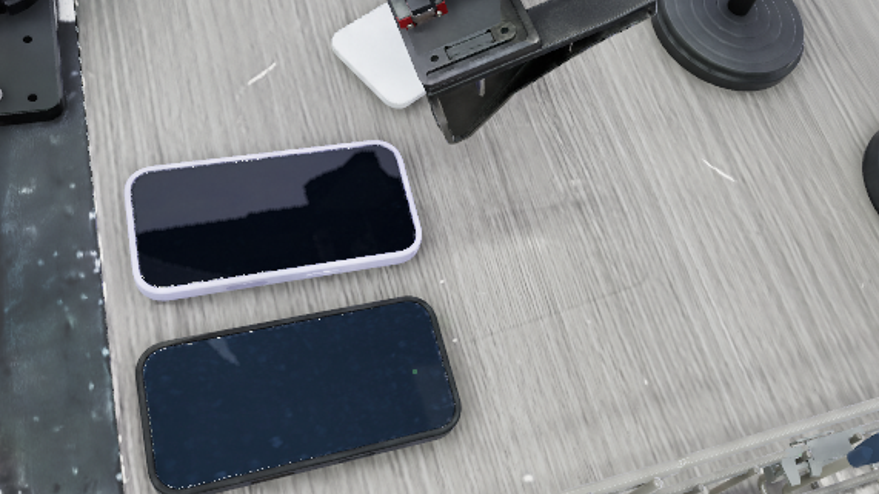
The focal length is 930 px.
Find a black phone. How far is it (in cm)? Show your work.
Position in the image: (399, 374)
Edges: (141, 428), (447, 356)
Span in pixels = sqrt((447 - 141)^2 + (428 - 356)^2) = 314 px
Real span ≈ 15.1 cm
Distance = focal length * real span / span in pixels = 930 * 15.1 / 314 = 44.7 cm
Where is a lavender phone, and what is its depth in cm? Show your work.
Position in the image: (194, 217)
Edges: (129, 237), (413, 201)
Span in pixels = sqrt((413 - 129)^2 + (237 - 201)^2) = 286 px
Real span ≈ 15.1 cm
Distance = focal length * real span / span in pixels = 930 * 15.1 / 286 = 49.1 cm
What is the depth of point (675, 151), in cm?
60.1
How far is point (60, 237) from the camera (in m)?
0.482
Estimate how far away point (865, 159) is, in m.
0.626
